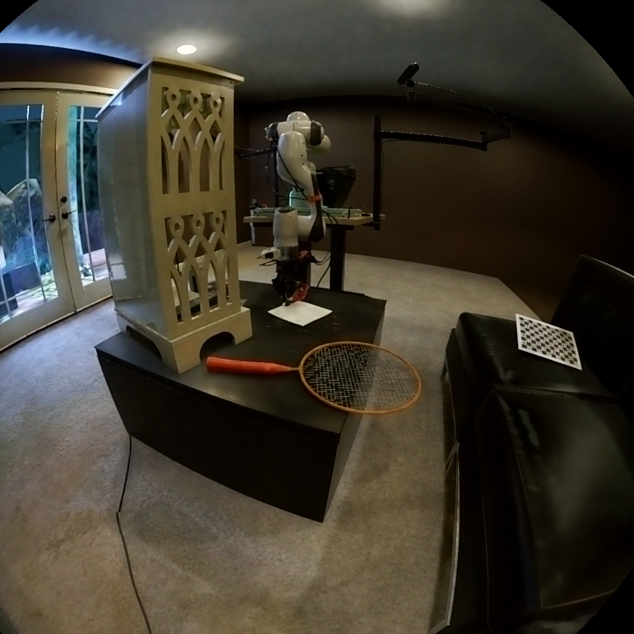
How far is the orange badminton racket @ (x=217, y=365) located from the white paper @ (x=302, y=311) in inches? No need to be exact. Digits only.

18

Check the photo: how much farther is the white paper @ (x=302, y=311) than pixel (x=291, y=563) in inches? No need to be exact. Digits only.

19

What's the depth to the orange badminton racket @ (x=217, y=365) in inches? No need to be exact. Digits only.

25

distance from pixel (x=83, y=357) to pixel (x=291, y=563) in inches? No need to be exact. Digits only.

63

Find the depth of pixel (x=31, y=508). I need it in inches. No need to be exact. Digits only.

17

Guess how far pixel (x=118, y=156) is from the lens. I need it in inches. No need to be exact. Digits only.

20

